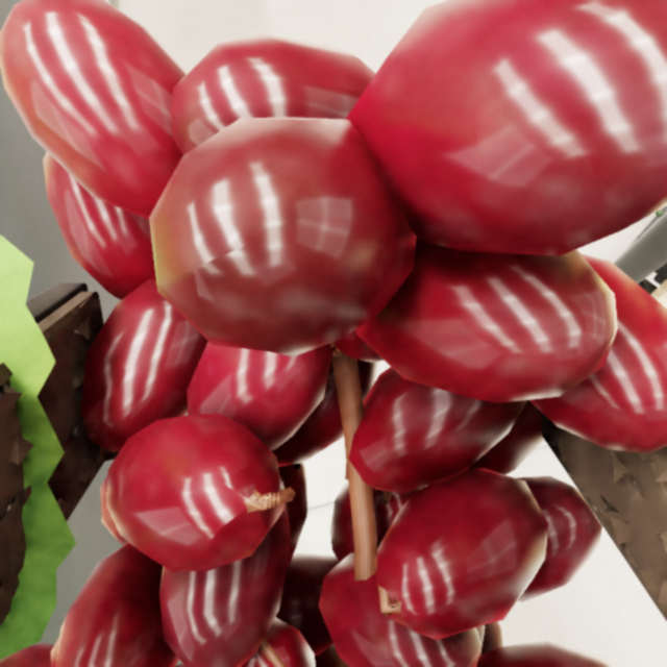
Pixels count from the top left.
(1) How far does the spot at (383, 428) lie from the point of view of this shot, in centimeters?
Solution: 6.7 centimeters
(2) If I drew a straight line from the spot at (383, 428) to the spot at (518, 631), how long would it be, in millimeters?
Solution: 808 millimeters
